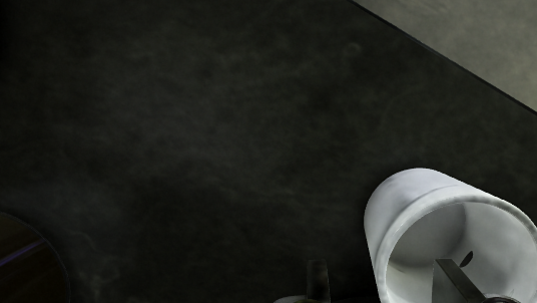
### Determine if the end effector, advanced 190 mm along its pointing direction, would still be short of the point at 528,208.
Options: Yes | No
No

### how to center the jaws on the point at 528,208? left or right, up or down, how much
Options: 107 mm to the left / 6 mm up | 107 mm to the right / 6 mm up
107 mm to the right / 6 mm up

